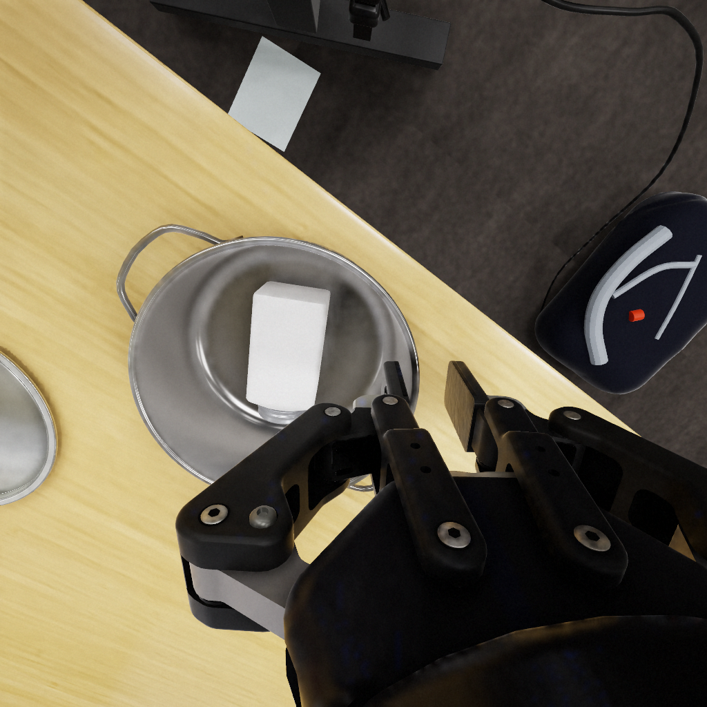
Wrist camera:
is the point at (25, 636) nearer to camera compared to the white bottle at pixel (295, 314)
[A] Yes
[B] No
B
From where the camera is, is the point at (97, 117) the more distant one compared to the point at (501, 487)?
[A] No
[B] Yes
B
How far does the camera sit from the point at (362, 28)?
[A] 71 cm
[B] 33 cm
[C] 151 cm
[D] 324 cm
B
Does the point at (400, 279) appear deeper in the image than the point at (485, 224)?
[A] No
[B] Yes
A
